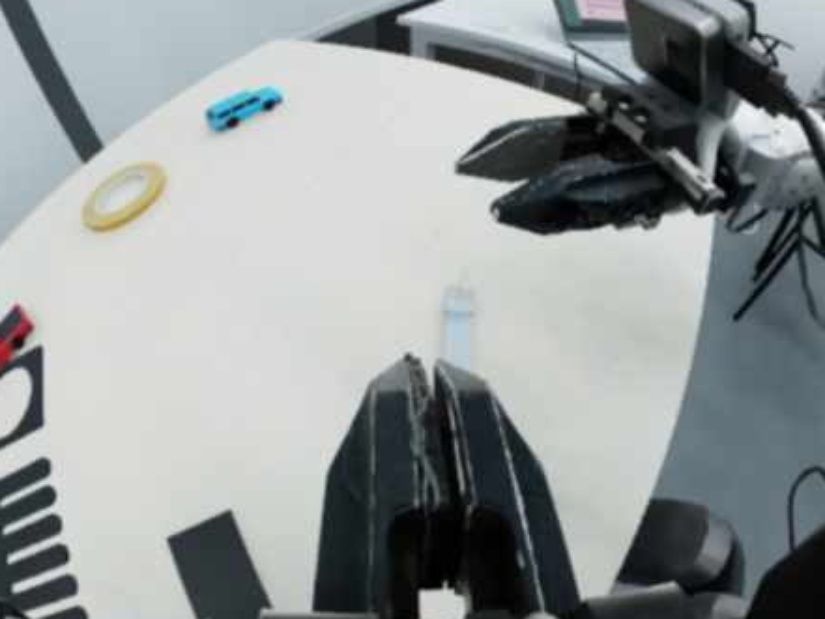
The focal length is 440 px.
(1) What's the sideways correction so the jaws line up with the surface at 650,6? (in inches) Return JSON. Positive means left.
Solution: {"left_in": -3.3}
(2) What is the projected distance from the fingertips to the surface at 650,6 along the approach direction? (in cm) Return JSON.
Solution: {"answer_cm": 6.8}
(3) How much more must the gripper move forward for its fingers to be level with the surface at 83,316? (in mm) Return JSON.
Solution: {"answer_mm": 232}
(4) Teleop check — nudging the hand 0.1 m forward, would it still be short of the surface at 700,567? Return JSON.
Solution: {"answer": false}
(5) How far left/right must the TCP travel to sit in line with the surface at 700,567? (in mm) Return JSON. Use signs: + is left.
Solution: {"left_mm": -288}
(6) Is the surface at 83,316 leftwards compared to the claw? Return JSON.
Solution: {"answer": true}
